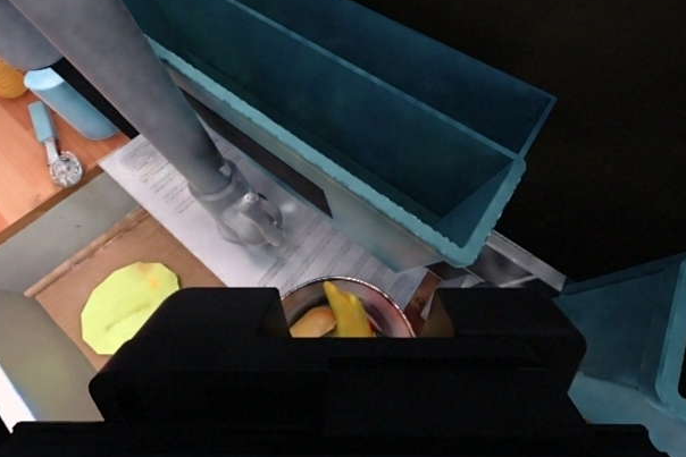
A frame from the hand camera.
<question>wrist camera: gripper needs up or down to point at the tap lever at pixel [261, 226]?</question>
<answer>Up</answer>
<question>How far to go forward till I'm level with the tap lever at pixel [261, 226]? I need it in cm.</question>
<answer>~5.4 cm</answer>
<question>Do we move right or left to line up with the tap lever at pixel [261, 226]?</question>
<answer>Left</answer>
